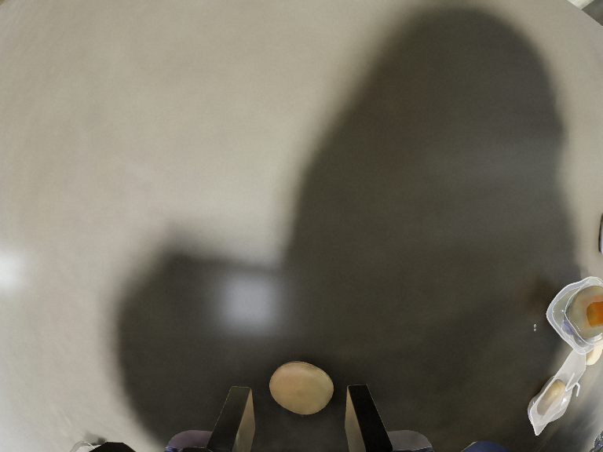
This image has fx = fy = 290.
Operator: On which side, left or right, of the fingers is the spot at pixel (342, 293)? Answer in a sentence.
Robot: Aligning the TCP with the spot at pixel (342, 293) requires a shift to the right.
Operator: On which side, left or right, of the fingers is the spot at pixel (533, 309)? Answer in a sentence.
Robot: Aligning the TCP with the spot at pixel (533, 309) requires a shift to the right.
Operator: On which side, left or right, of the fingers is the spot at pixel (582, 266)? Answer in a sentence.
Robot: Aligning the TCP with the spot at pixel (582, 266) requires a shift to the right.
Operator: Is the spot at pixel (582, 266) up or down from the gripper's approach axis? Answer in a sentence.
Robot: To aim directly at the spot at pixel (582, 266), the end effector must shift, in its own frame, up.
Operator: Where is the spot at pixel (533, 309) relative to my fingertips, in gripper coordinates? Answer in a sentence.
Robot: The hand-frame displacement from the fingertips to the spot at pixel (533, 309) is 111 mm right, 28 mm up and 8 mm forward.
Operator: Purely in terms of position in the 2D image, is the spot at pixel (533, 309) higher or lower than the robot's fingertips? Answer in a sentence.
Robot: In the 2D image, the spot at pixel (533, 309) appears higher than the robot's fingertips.
